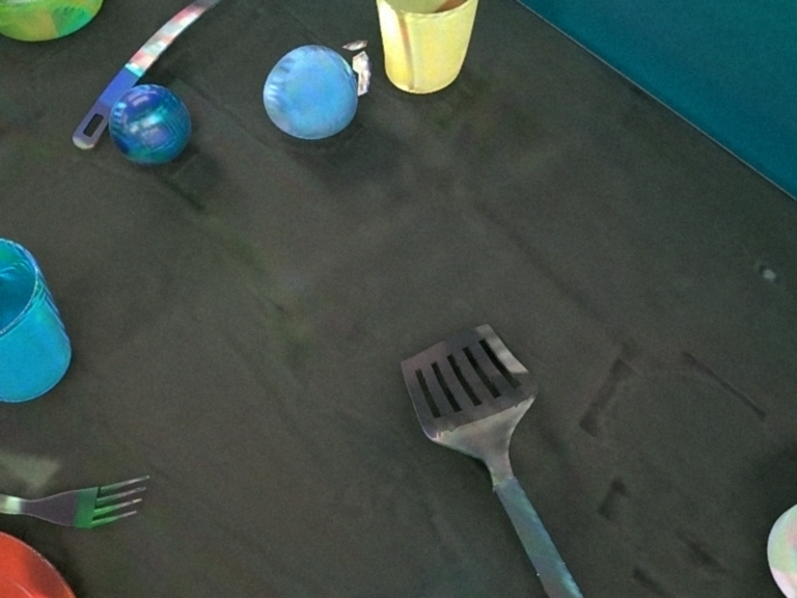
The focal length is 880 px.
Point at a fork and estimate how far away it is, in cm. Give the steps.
Pixel: (79, 508)
Edge pixels: (72, 491), (75, 527)
Size in the image = √((75 − 72)² + (527 − 491)²) = 36 px
Physical size ≈ 2.1 cm
Depth = focal length × physical size ÷ size in the image = 880 × 2.1 ÷ 36 = 51.3 cm
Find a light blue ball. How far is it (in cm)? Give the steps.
Pixel: (301, 92)
Edge pixels: (264, 85), (357, 98)
Size in the image = √((357 − 264)² + (98 − 85)²) = 94 px
Physical size ≈ 6.7 cm
Depth = focal length × physical size ÷ size in the image = 880 × 6.7 ÷ 94 = 62.7 cm
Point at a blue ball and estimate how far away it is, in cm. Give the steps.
Pixel: (152, 132)
Edge pixels: (109, 125), (190, 125)
Size in the image = 190 − 109 = 81 px
Physical size ≈ 5.5 cm
Depth = focal length × physical size ÷ size in the image = 880 × 5.5 ÷ 81 = 59.8 cm
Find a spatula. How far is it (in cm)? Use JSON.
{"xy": [462, 430], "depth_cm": 46.5}
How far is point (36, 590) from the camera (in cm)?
46.2
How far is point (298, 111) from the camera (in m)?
0.615
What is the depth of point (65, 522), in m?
0.488
